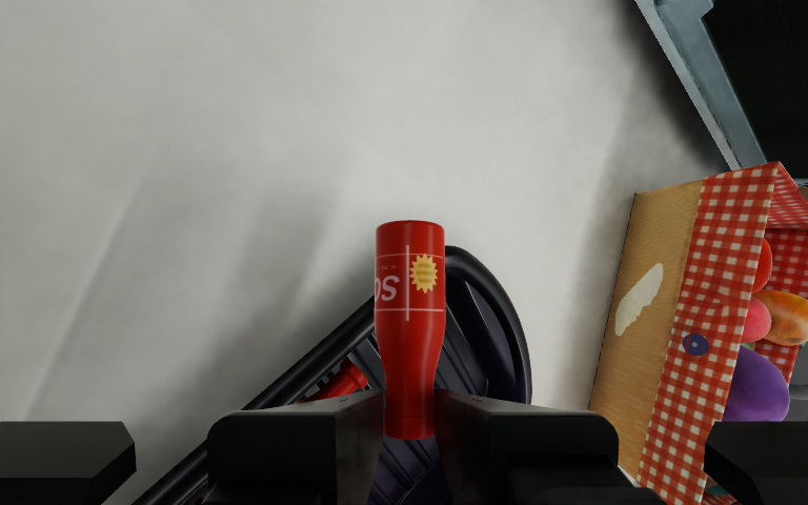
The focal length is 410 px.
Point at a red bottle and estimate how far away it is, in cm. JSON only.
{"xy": [416, 276], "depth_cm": 14.9}
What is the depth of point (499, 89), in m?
0.26
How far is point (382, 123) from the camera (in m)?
0.21
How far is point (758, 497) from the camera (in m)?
0.07
